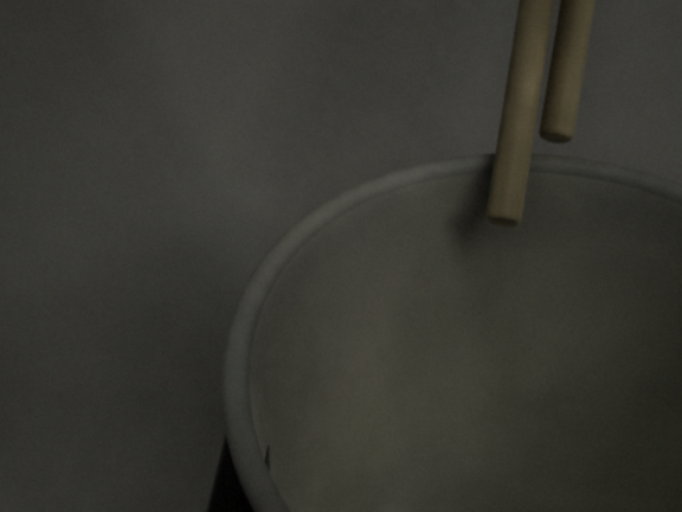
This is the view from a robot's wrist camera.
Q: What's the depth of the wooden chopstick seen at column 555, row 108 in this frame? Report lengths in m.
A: I'd estimate 0.163 m.
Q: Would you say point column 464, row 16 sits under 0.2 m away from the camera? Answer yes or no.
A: no
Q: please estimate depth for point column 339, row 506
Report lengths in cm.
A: Its depth is about 19.6 cm.
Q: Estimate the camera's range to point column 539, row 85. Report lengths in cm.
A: 16.3 cm or so.
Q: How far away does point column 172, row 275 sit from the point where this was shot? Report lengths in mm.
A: Approximately 258 mm.
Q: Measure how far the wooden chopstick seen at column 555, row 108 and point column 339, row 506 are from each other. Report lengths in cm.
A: roughly 8.4 cm
